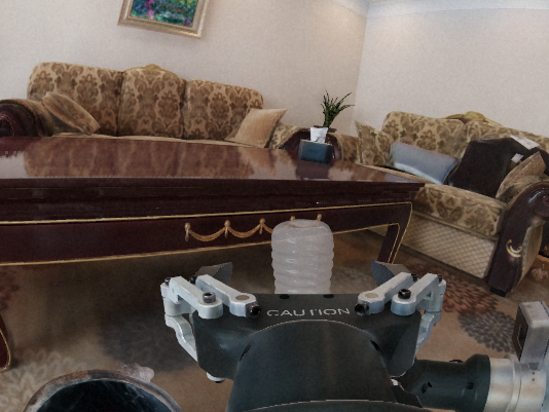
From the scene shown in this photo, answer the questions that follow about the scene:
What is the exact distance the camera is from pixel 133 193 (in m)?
0.643

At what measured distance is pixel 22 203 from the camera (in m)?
0.522

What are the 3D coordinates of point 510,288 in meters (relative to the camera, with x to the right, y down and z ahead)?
(1.224, 0.448, 1.289)

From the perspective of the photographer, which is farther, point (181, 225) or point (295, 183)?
point (295, 183)

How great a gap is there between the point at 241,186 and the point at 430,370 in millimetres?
624

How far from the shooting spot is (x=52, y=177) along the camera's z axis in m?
0.525

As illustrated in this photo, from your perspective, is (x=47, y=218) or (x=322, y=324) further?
(x=47, y=218)

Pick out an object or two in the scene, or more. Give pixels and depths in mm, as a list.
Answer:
- dark tissue box [313,150]: 1408 mm
- translucent plastic bottle [293,266]: 258 mm

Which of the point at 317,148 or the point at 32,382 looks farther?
the point at 317,148

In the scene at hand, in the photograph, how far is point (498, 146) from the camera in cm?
153.9

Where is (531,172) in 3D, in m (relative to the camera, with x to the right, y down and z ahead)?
(1.404, -0.174, 1.322)

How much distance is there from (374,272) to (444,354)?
99.5cm

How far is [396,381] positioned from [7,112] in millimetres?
1994

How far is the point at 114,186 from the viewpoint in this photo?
602mm

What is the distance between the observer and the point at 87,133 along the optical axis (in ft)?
5.327

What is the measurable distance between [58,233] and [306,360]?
70.3 centimetres

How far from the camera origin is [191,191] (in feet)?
2.376

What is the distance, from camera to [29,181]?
0.489 meters
